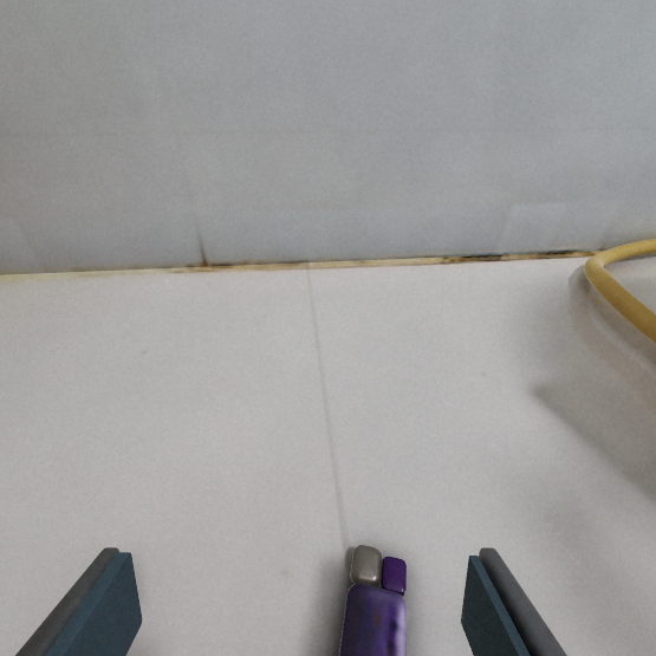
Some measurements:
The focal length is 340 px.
[INFO] range to the purple lighter near [364, 634]: 0.117 meters
[INFO] range to the point at [114, 20]: 0.239 meters
[INFO] range to the yellow hose near [632, 309]: 0.265 meters
[INFO] range to the point at [647, 161]: 0.342 meters
[INFO] range to the point at [255, 229]: 0.338 meters
[INFO] range to the point at [37, 565]: 0.140 meters
[INFO] the point at [406, 316] distance from lens: 0.296 meters
[INFO] the point at [192, 163] depth value: 0.297 meters
